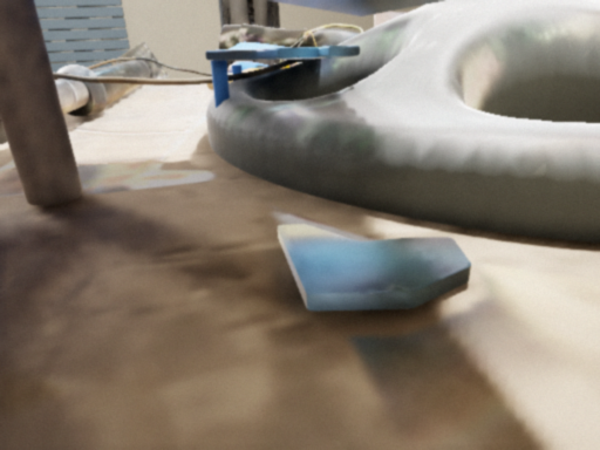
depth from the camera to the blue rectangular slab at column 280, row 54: 20.9 cm
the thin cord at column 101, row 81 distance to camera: 30.6 cm
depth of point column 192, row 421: 7.4 cm
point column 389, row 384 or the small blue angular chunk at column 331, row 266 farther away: the small blue angular chunk at column 331, row 266
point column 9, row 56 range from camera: 15.1 cm
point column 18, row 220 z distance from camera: 16.2 cm
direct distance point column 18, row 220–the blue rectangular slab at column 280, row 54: 13.8 cm
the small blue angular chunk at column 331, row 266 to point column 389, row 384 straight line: 3.7 cm
